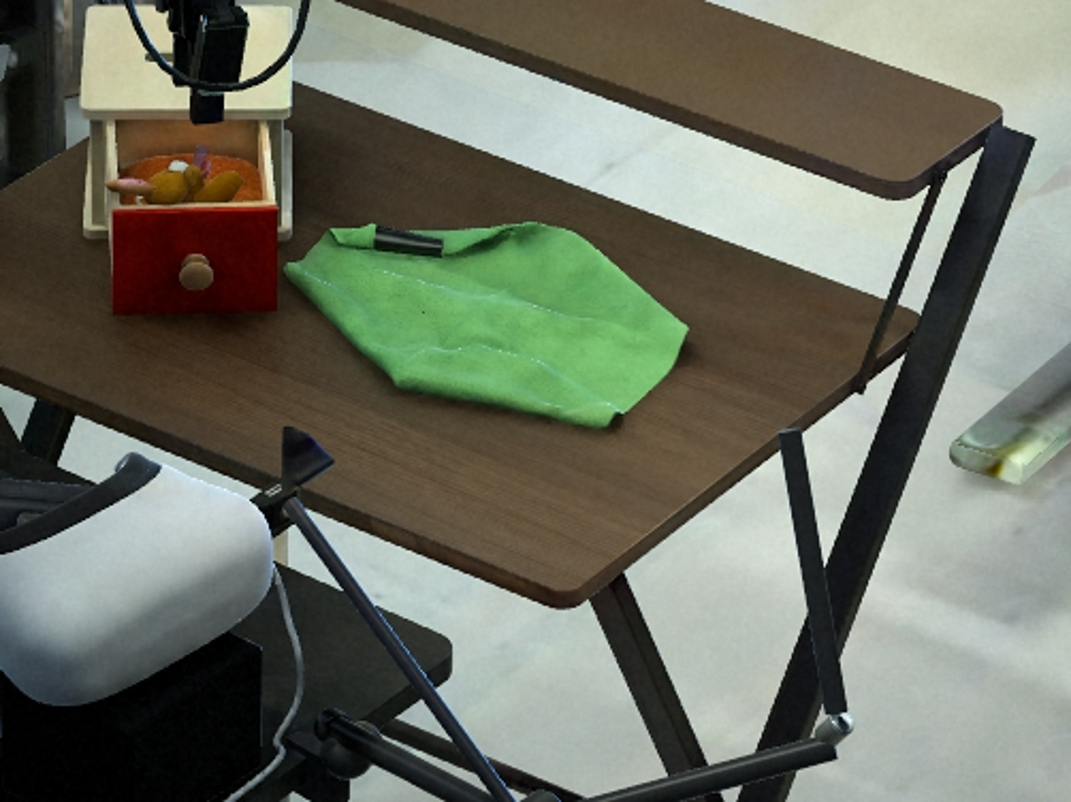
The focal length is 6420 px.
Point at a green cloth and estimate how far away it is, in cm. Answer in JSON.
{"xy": [585, 333], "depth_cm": 449.3}
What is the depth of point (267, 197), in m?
4.46
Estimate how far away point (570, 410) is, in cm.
440.4
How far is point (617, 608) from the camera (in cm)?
429.9
